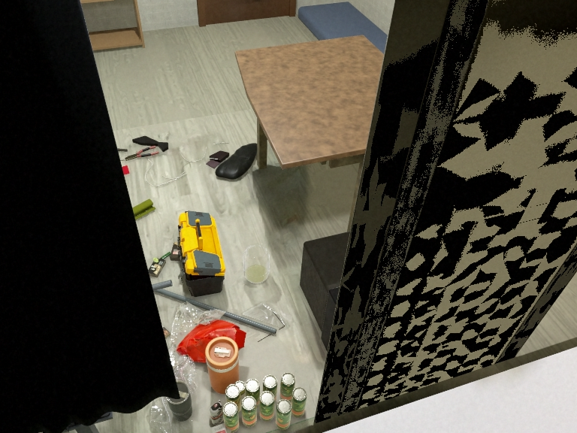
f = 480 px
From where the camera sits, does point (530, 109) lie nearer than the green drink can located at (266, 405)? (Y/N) Y
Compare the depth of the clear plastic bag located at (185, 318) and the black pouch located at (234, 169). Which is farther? the black pouch
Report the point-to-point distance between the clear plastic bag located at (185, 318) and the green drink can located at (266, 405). 1.9 feet
